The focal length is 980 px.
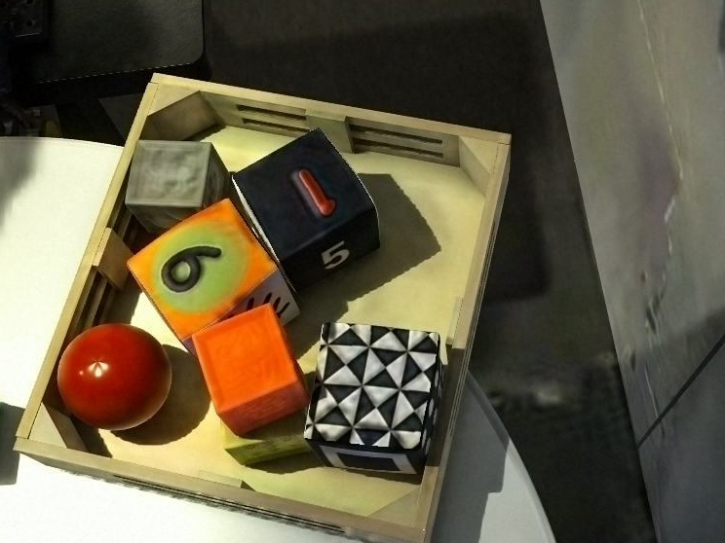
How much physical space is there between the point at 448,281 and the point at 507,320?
44.30 inches

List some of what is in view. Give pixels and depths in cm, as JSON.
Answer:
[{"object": "orange block", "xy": [268, 371], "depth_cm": 60.2}, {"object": "black block", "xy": [318, 189], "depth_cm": 67.2}, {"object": "red round toy", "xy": [92, 387], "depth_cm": 64.7}, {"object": "triangle patterned block", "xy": [371, 370], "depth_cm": 62.1}]

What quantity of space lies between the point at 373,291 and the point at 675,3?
0.65 meters

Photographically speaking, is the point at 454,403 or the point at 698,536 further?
the point at 698,536

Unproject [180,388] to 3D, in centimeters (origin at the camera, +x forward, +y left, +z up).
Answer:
(71.3, 13.1, -8.5)

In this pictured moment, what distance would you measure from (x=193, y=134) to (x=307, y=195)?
0.546ft

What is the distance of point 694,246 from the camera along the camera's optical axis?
120.3 centimetres

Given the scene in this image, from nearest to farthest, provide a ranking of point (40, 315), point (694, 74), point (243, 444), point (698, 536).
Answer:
point (243, 444) < point (40, 315) < point (694, 74) < point (698, 536)

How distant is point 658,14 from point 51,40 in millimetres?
736

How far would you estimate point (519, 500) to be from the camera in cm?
66.4

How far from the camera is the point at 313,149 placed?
26.95 inches

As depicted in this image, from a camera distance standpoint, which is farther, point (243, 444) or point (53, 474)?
point (53, 474)

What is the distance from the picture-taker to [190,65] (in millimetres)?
912

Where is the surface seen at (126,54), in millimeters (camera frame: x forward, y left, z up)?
(921, 220, 203)

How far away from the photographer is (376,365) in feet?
2.04

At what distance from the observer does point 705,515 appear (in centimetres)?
132.3

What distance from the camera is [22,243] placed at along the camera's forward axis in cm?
77.7

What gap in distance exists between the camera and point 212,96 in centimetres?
75.5
